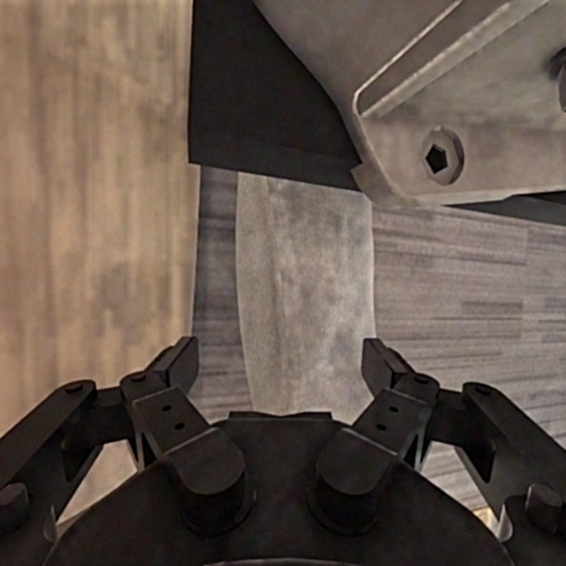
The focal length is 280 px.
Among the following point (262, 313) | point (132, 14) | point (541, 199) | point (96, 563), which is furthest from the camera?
point (262, 313)

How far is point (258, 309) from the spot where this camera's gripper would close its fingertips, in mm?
53

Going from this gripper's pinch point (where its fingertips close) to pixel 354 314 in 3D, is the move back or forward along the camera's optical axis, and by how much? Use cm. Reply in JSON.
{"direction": "forward", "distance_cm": 5.7}

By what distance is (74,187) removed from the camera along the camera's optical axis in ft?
0.380

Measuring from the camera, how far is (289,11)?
6.3 cm

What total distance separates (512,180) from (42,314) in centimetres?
18.1

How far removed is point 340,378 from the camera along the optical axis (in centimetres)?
19.1

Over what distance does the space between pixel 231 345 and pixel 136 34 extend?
0.450 meters

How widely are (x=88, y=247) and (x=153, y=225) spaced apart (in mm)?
35

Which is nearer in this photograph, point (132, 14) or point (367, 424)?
point (367, 424)

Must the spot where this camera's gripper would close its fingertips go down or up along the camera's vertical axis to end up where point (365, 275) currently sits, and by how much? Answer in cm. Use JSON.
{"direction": "up", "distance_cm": 4.2}

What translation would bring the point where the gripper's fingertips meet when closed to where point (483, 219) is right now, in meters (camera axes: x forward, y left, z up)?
(0.551, -0.508, 0.196)

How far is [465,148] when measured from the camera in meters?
0.084

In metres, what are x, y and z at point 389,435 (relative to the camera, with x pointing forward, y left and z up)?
(0.066, -0.025, -0.036)

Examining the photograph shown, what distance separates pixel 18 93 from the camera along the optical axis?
0.335 ft

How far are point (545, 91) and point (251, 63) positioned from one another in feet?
0.263

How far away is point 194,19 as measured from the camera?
6.2cm

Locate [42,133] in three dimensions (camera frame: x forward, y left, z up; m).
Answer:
(0.107, 0.093, 0.058)

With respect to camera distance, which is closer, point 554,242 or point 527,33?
point 527,33

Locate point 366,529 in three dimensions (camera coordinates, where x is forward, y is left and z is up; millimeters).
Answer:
(50, -15, -45)

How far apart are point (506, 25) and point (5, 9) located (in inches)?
6.13

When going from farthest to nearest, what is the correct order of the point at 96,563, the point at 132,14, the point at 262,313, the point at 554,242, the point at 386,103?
1. the point at 554,242
2. the point at 262,313
3. the point at 132,14
4. the point at 386,103
5. the point at 96,563

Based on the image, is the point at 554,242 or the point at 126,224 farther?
the point at 554,242

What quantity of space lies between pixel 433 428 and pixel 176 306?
148mm

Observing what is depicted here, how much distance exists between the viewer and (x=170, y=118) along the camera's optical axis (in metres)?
0.156

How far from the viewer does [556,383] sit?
2.703ft

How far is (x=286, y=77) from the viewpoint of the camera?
69 millimetres
